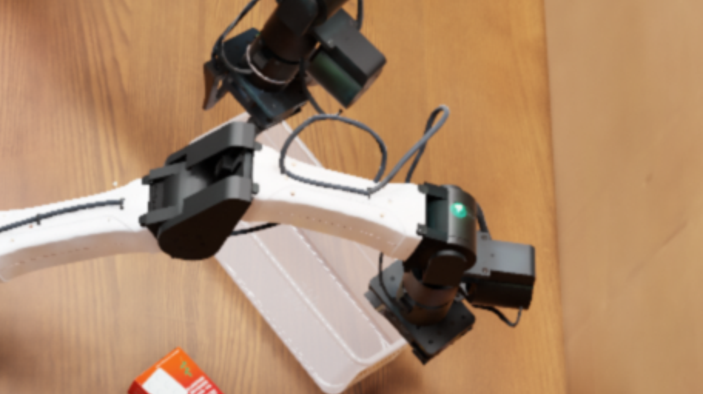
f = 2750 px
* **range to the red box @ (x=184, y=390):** 2.9 metres
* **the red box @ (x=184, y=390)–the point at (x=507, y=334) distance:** 0.4 metres
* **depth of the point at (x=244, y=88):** 2.9 metres
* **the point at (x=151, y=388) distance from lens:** 2.9 metres
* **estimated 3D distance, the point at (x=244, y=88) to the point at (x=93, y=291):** 0.3 metres
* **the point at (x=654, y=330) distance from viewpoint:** 3.0 metres
